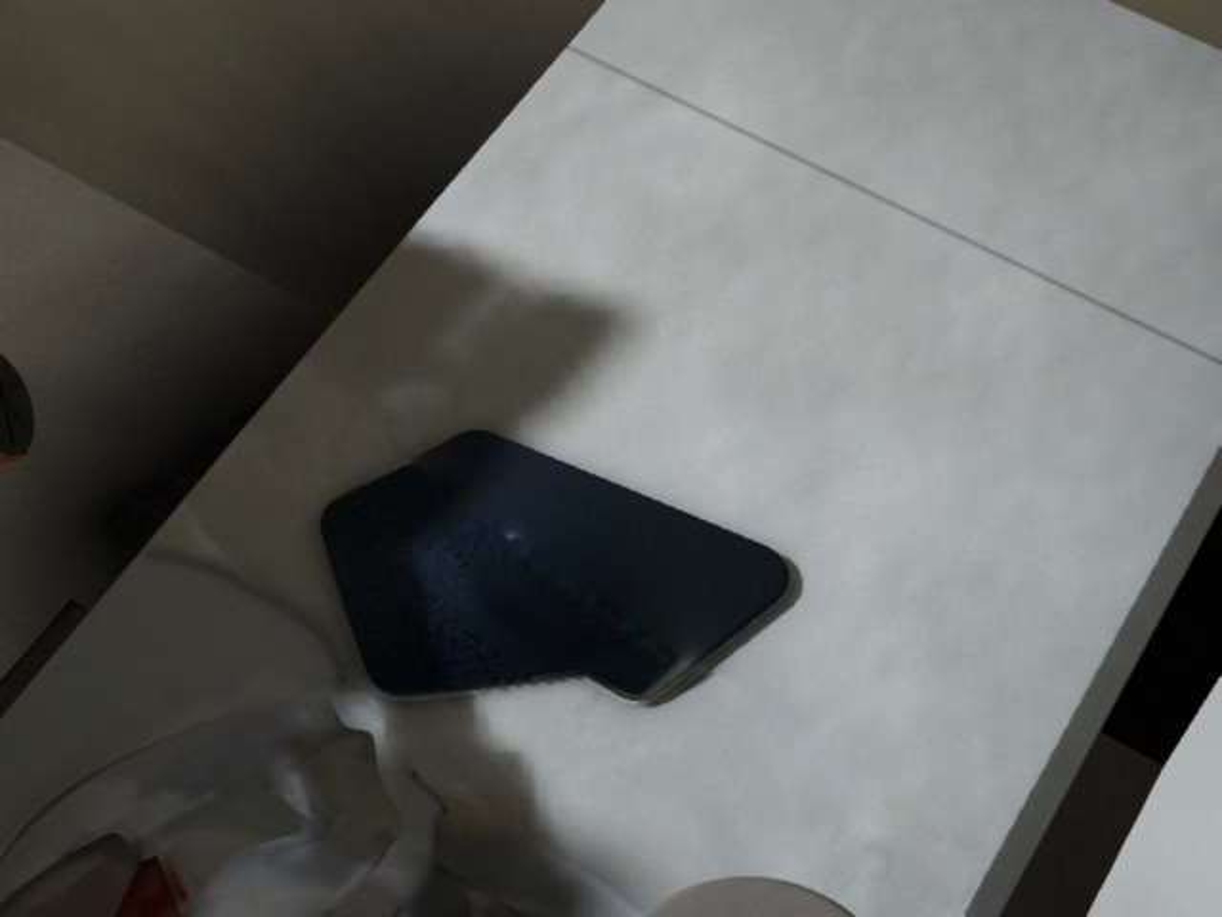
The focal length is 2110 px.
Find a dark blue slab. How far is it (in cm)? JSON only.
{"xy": [484, 545], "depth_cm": 130.2}
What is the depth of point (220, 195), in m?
2.591
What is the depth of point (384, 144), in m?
2.284
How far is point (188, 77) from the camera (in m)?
2.411
